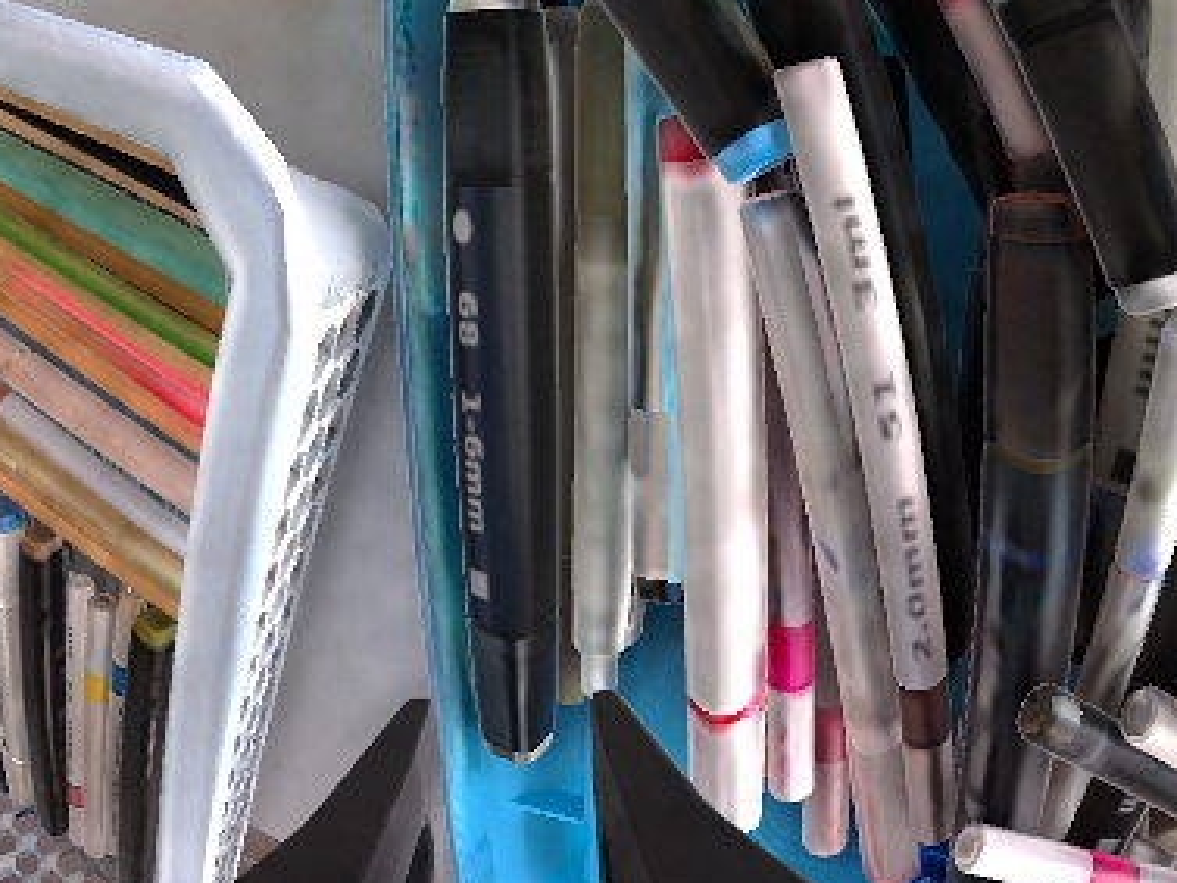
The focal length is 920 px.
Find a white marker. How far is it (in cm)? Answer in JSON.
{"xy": [716, 410], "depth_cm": 13.6}
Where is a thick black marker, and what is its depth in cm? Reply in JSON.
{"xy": [501, 216], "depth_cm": 14.2}
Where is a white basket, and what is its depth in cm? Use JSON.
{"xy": [279, 354], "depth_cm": 11.2}
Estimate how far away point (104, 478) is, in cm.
22.3
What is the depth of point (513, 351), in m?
0.15
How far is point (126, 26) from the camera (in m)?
0.19
